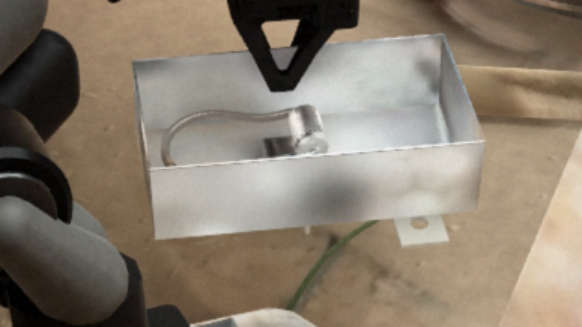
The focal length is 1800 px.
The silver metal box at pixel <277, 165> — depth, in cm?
98.1 cm or so.
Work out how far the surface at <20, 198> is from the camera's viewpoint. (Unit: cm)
That's 68.1 cm.
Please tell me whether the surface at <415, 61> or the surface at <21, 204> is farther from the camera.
The surface at <415, 61>.
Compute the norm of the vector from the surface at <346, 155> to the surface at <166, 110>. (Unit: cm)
That's roughly 13.6 cm.
